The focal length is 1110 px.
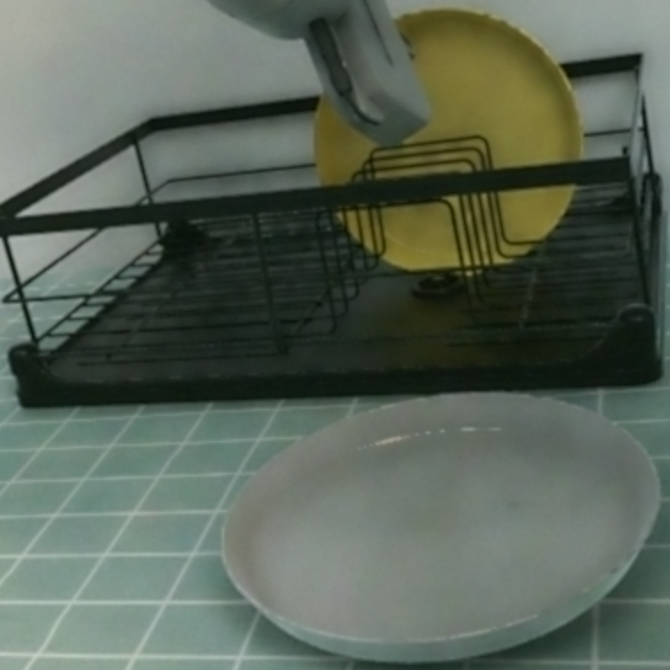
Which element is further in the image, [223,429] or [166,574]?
[223,429]

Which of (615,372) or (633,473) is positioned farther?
(615,372)

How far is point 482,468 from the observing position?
1.737 ft

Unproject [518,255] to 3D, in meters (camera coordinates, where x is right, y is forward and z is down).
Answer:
(0.125, 0.775, -0.054)

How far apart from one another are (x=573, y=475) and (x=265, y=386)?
24.6 centimetres

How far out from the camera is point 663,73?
0.865 meters

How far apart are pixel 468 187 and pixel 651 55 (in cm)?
31.8

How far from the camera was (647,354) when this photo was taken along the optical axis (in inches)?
24.88

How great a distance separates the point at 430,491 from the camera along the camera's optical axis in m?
0.520

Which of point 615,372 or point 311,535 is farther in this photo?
point 615,372

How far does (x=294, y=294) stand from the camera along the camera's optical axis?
33.38 inches

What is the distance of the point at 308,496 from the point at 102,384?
249 mm

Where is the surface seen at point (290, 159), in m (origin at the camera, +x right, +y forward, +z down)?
(-0.038, 0.967, -0.150)

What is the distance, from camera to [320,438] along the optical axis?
0.552m

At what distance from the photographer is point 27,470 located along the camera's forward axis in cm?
66.8

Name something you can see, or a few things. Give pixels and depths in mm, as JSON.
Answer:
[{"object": "light grey plate", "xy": [541, 494], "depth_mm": 500}, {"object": "black dish rack", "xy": [466, 340], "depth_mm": 711}]

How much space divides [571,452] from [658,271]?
270 millimetres

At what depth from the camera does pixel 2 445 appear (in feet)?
2.327
